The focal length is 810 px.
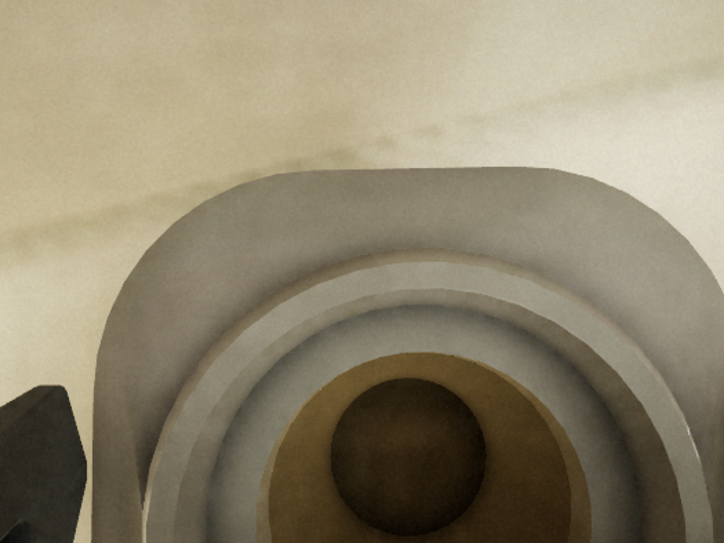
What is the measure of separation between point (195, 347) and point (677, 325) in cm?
5.9

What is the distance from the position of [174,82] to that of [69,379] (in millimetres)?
89

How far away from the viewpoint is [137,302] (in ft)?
0.336

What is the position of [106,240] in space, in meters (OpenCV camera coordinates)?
(-0.057, -0.007, 0.183)

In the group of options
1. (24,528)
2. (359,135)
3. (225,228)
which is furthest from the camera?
(359,135)

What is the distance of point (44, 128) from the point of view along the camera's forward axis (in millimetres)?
128

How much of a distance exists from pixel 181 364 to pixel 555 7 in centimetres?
8.0

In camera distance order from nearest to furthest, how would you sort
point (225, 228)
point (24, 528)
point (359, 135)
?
point (24, 528) < point (225, 228) < point (359, 135)

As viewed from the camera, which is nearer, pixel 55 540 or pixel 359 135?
pixel 55 540

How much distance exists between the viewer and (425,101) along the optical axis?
0.157 metres

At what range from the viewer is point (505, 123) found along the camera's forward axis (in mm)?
180

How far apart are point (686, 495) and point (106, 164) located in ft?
0.368

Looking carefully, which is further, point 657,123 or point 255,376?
point 657,123

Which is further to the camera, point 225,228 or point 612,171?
point 612,171

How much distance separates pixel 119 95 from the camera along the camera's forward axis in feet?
0.400

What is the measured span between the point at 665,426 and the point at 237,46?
2.96 inches

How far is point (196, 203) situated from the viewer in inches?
7.10

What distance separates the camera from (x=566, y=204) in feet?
0.331

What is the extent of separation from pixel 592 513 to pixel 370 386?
0.070 metres

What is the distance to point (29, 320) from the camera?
18.4 centimetres

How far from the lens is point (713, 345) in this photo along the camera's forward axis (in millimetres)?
99

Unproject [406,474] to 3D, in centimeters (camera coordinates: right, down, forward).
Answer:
(0.9, 4.2, 16.5)

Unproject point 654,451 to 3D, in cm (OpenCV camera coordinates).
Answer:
(3.3, 2.1, 9.1)
